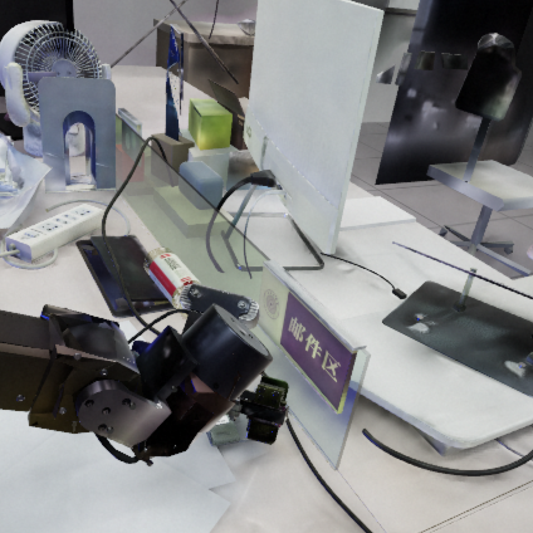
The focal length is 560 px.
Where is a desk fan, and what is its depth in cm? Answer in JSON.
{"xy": [11, 65], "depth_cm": 121.4}
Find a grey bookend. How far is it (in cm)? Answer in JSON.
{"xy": [58, 103], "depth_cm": 111.5}
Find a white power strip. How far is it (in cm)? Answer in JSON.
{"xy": [69, 225], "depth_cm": 99.9}
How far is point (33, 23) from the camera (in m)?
1.268
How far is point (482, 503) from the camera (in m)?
0.613
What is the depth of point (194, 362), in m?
0.380
